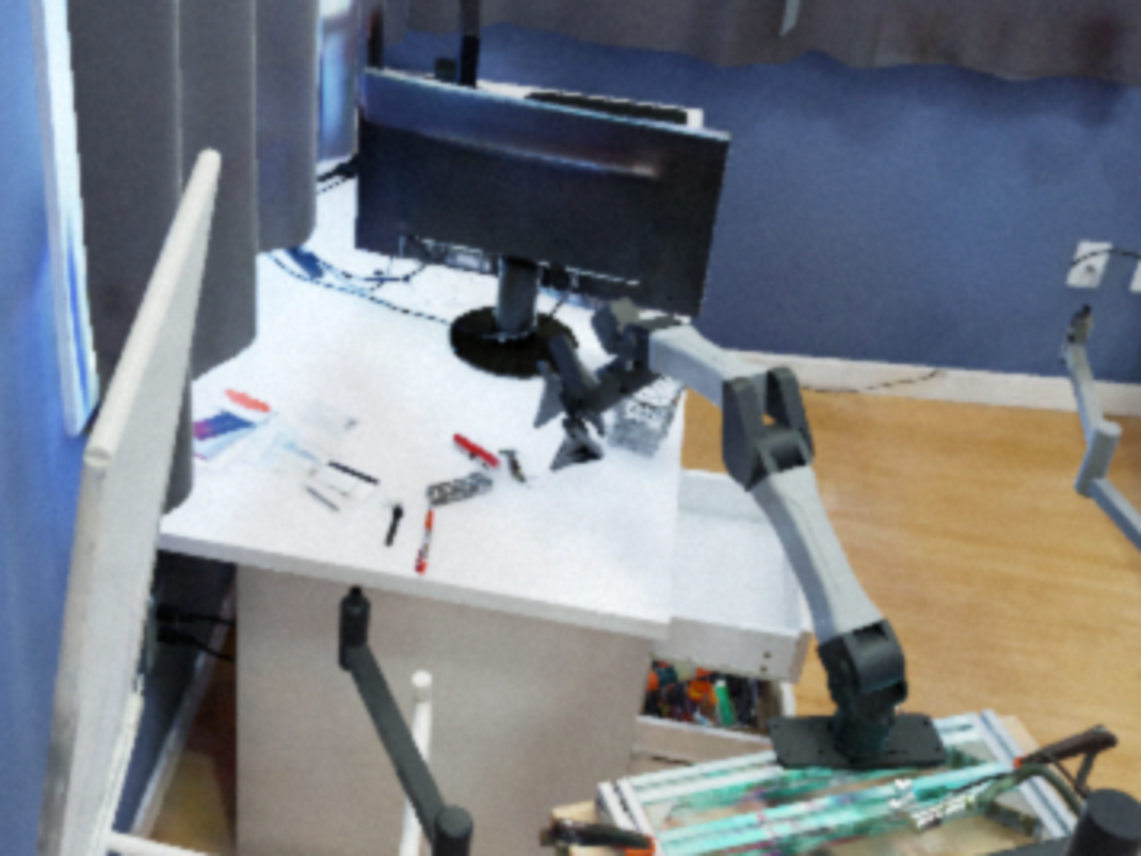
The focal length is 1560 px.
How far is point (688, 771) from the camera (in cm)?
177.7
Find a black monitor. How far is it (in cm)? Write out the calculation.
Pixel: (605, 202)
Opposite edges: (355, 208), (708, 272)
Size in pixels = √((708 - 355)² + (272 - 208)²) = 359 px
Actual size ≈ 56.3 cm
Distance = focal length · actual size / size in pixels = 1560 · 56.3 / 359 = 244.6 cm
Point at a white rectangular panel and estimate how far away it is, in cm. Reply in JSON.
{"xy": [100, 589], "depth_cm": 103.7}
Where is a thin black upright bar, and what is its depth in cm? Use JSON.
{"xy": [468, 36], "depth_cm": 250.1}
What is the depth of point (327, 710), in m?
2.31
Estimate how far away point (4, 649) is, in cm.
177.5
